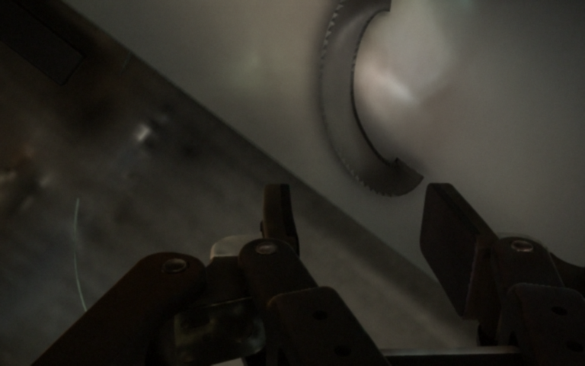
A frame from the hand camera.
pre-approach TCP alignment for the spot at pixel (181,13): left 59 mm, up 44 mm
range to the spot at pixel (311,49) from gripper tips: 111 mm
the dark grey crescent approach depth from the jaw tips: 100 mm
tool tip to the spot at pixel (156,38): 132 mm
